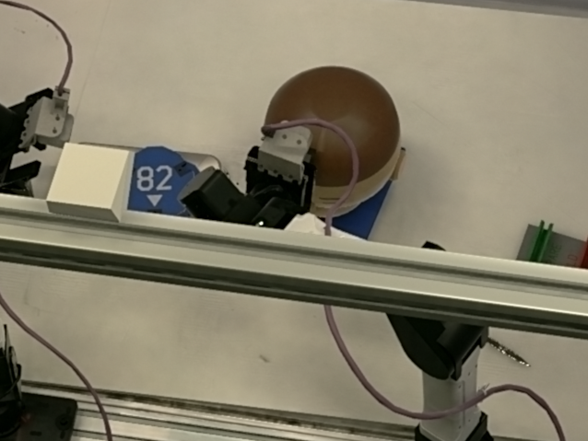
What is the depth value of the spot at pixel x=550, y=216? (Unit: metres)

2.46

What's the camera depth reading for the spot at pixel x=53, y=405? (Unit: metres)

2.31

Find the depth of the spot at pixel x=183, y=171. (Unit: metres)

2.45

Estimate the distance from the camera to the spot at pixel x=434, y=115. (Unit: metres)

2.55

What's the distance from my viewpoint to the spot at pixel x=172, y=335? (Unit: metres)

2.39

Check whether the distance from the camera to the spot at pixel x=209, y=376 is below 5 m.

Yep.

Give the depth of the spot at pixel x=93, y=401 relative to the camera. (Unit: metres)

2.36

